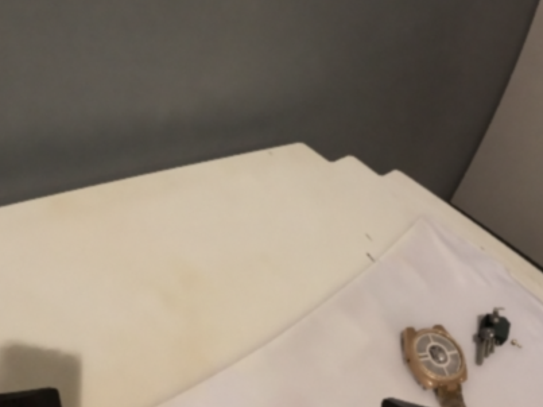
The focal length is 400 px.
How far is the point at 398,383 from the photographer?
27.4 centimetres

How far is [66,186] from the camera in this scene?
374 mm

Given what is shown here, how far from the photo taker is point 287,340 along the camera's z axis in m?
0.286

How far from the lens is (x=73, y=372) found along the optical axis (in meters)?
0.217

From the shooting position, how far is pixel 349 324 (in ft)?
1.027

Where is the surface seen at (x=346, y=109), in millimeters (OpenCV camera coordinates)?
(135, -164, 685)

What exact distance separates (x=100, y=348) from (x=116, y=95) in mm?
235

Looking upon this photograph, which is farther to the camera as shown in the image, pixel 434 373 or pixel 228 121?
pixel 228 121

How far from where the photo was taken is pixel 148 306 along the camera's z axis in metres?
0.279

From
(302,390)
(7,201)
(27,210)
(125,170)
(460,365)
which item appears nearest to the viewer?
(302,390)

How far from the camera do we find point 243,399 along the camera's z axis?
0.237 meters

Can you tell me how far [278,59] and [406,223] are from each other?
26.0cm

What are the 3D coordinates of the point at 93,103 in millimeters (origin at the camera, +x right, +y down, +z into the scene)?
(-168, -91, 340)

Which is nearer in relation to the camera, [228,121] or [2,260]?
[2,260]

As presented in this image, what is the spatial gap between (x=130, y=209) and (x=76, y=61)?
145 mm

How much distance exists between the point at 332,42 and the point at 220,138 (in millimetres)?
219

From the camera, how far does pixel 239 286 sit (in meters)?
0.322
